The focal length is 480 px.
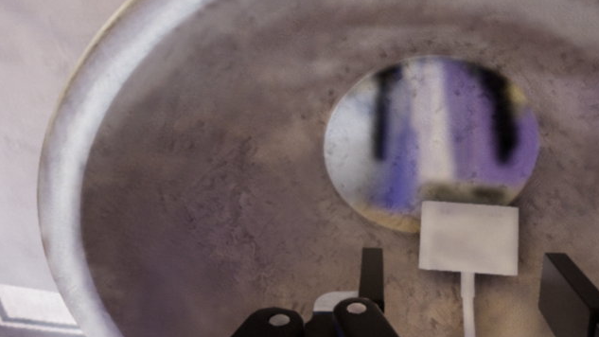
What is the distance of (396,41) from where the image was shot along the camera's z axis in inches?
5.86

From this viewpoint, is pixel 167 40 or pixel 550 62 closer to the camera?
pixel 167 40

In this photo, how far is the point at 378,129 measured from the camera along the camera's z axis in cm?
17.2

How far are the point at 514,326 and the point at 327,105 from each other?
11.7 cm

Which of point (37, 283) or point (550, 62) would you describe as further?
point (37, 283)

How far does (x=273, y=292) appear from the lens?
19.1cm

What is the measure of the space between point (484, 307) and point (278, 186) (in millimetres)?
100

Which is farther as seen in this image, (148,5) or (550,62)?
(550,62)

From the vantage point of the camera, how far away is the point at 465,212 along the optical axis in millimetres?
175

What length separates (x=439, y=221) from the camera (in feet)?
0.578

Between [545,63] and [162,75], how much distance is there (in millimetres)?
113

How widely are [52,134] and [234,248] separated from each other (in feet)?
0.304

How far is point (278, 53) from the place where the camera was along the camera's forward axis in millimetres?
142

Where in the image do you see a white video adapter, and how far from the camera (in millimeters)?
[476, 225], 174 millimeters

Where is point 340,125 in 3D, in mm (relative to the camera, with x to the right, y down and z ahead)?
(15, -16, 174)

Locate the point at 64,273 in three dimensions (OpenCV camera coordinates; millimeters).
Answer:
(-56, 25, 124)

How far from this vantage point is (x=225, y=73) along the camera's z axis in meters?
0.137

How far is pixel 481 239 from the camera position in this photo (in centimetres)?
17.3
